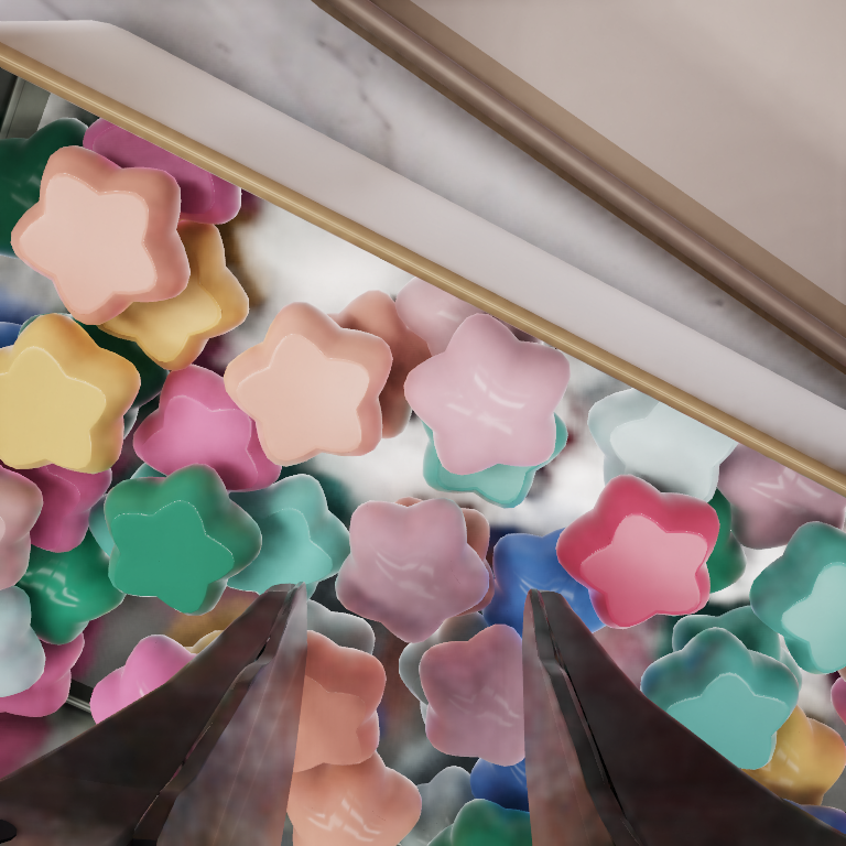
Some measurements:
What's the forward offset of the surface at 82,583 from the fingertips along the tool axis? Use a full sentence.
Along the tool axis, the surface at 82,583 sits beyond the tool tip by 1.3 centimetres.
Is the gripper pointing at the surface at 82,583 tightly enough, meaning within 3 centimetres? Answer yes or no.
No
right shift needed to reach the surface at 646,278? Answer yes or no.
Yes
